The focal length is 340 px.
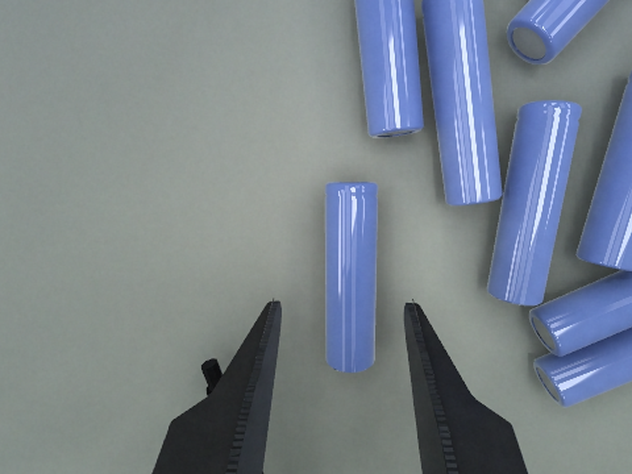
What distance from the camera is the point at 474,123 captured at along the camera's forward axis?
99mm

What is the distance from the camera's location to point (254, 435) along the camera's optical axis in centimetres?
6.7

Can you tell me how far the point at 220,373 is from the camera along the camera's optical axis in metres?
0.12

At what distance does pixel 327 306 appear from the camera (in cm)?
11.9

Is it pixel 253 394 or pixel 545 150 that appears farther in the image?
pixel 545 150

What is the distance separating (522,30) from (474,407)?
10.9 cm

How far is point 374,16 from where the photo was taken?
9.8 cm

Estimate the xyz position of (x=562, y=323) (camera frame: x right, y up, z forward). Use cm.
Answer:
(8.4, -2.9, 10.9)

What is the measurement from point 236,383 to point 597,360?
121 millimetres

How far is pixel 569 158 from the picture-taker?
0.10 meters

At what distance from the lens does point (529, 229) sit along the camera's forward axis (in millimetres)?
103

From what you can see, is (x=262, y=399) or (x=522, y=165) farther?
(x=522, y=165)

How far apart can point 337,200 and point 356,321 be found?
0.133 feet

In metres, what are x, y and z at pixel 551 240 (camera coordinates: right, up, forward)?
(0.076, -0.001, 0.104)

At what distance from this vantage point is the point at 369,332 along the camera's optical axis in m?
0.12

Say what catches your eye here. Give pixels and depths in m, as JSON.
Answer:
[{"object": "light blue battery", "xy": [353, 198], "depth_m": 0.107}]

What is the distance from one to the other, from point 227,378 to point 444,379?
4.3 cm
